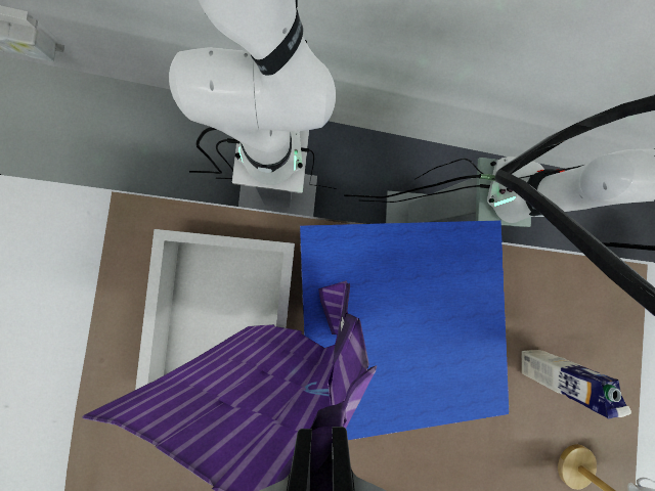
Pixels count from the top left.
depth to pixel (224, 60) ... 36.3 cm
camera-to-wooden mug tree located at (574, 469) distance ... 77.1 cm
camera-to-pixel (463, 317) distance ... 62.2 cm
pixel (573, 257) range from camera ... 79.6 cm
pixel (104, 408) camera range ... 30.9 cm
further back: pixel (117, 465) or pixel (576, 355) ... pixel (576, 355)
